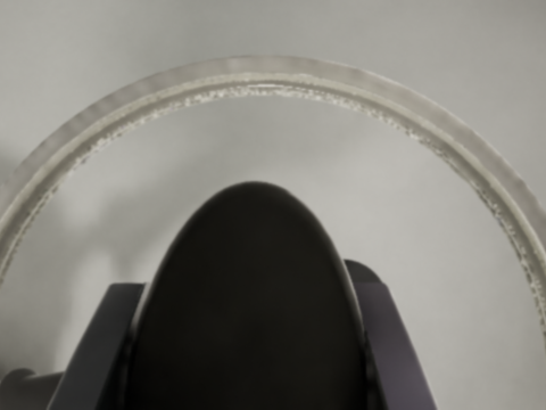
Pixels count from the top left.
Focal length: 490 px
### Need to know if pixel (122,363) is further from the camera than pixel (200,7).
no

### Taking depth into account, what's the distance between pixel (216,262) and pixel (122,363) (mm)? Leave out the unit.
18

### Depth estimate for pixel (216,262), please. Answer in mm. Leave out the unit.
68

